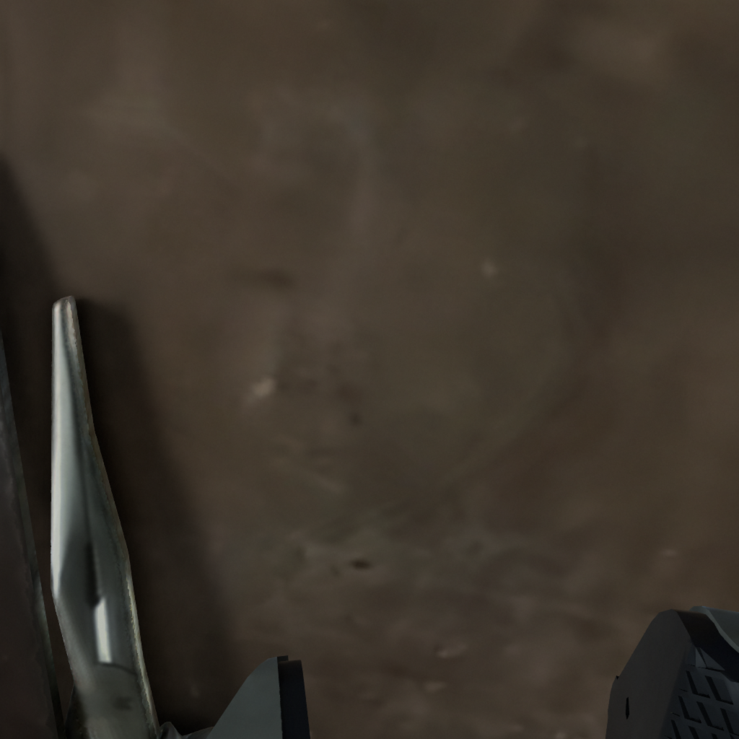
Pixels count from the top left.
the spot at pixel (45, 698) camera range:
7.1 inches
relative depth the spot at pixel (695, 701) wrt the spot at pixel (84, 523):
-4.5 inches
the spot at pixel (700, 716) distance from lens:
2.5 inches
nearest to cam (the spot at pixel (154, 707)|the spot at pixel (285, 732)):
the spot at pixel (285, 732)
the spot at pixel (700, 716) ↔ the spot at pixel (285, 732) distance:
1.4 inches
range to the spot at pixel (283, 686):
3.2 inches
